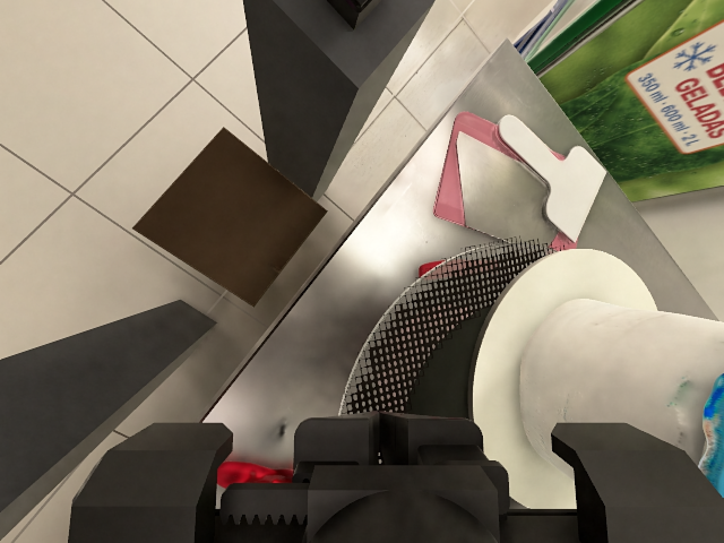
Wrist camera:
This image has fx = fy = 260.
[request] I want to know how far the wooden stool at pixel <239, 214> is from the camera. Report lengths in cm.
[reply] 53.5
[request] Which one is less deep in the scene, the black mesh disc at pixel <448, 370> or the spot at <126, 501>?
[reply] spot at <126, 501>
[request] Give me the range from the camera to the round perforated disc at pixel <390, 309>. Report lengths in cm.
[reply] 17.5
